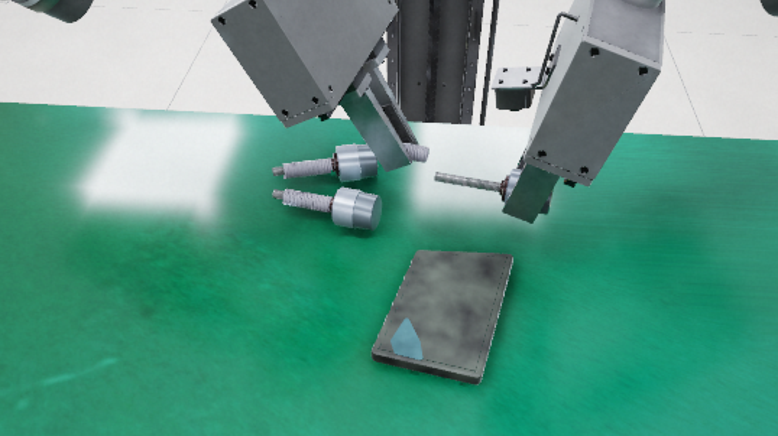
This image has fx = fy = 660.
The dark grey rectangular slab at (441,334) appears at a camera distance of 47.2 cm.
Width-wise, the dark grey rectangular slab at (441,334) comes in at 7.6 cm.
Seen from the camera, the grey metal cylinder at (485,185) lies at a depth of 51.2 cm.
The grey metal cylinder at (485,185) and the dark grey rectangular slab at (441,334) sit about 12.6 cm from each other.
